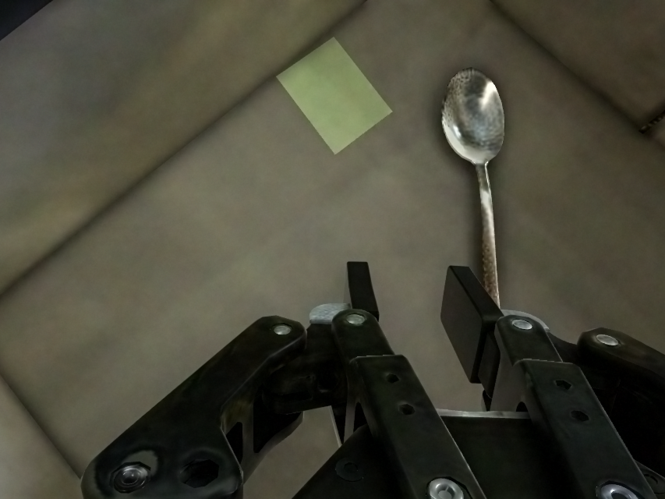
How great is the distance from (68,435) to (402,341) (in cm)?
14.6

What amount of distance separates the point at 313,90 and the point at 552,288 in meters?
0.147

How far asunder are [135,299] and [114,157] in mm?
62

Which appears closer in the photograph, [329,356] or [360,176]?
[329,356]

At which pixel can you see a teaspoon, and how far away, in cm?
(472, 132), 24.7 cm

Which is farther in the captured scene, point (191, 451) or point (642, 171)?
point (642, 171)

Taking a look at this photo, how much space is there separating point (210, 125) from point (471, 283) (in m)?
0.151

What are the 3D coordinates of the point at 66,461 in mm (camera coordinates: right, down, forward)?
(-109, 87, 202)

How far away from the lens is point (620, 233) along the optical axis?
24.2 cm

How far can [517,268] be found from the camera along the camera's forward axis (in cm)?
23.4

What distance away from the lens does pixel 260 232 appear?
0.230 meters

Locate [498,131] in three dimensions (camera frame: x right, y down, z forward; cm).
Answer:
(7.9, -5.6, 24.3)

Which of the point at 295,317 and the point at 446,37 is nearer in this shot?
the point at 295,317

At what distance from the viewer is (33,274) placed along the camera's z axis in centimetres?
21.9

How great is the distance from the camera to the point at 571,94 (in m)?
0.258

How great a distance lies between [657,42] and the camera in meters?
0.219

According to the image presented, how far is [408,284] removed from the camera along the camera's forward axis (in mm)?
229

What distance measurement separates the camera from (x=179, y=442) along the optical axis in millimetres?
84
